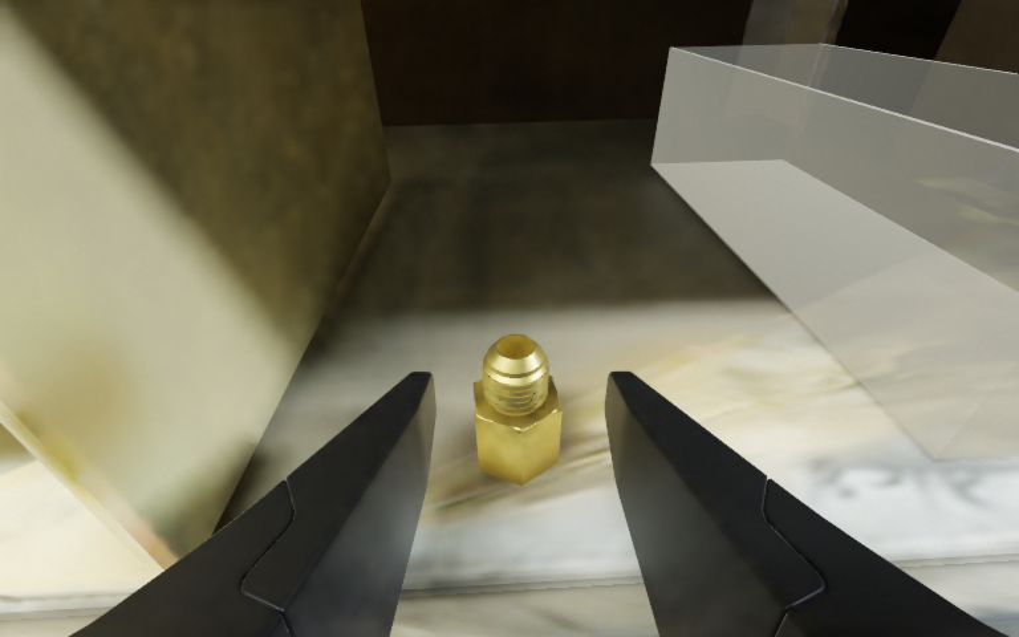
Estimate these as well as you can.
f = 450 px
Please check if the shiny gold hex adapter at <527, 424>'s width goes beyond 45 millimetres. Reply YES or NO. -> NO.
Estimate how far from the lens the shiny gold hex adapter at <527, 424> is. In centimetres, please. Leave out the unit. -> 9.2
